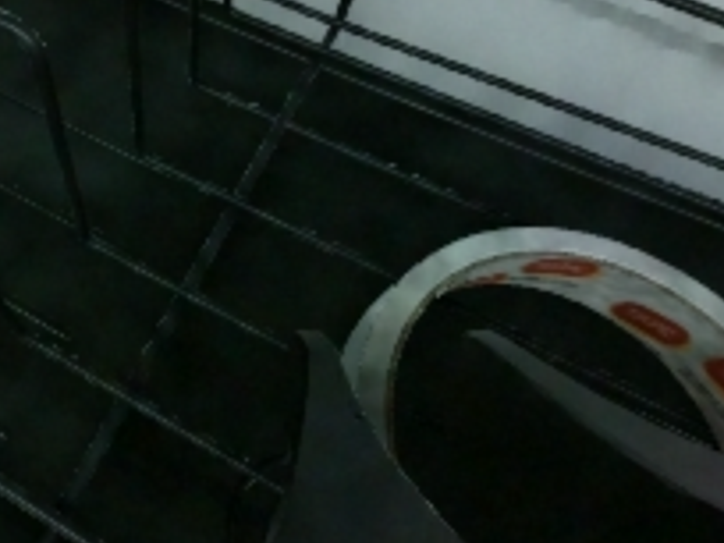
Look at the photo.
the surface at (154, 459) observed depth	14.9 cm
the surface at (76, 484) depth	12.1 cm
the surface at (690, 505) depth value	8.6 cm
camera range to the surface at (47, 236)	15.7 cm
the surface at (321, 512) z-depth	6.7 cm
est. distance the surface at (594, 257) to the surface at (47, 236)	13.5 cm
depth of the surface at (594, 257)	15.5 cm
